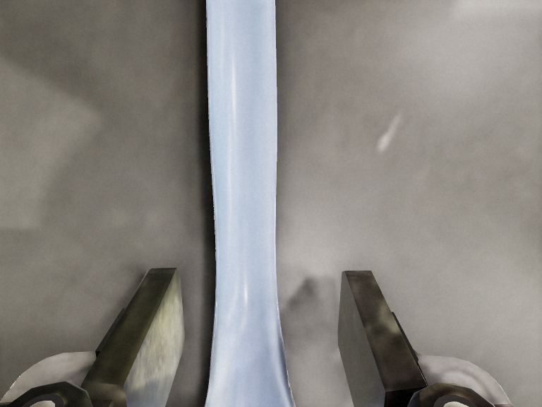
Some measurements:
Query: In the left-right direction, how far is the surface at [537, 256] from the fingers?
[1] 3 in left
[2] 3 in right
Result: [2]
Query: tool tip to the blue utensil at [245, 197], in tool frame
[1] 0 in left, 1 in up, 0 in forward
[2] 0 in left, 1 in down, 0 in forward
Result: [1]
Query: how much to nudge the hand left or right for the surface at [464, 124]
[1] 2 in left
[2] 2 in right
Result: [2]
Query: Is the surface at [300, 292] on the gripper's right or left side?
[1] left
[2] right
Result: [2]
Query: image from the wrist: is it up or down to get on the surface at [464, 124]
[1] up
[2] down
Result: [1]
